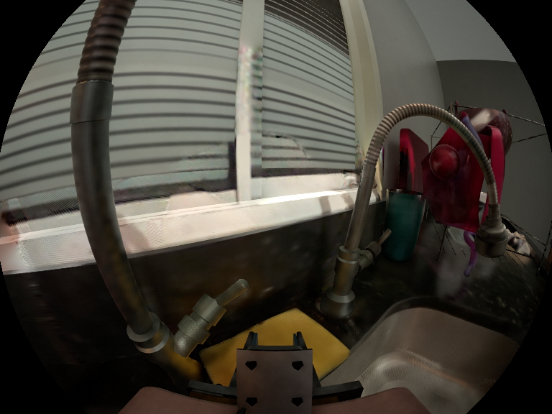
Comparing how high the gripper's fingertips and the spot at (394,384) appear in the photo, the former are higher.
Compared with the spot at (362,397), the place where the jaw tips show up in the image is higher.
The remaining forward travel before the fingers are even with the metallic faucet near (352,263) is 6.4 centimetres.
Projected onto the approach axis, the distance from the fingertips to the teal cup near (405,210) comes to 15.9 centimetres.
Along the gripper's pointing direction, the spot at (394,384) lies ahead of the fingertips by 6.4 centimetres.
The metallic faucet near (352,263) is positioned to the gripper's right.
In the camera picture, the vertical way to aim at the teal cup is up.
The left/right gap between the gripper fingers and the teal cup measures 24.2 centimetres right.
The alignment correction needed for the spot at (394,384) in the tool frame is 20.2 centimetres right and 18.4 centimetres down.
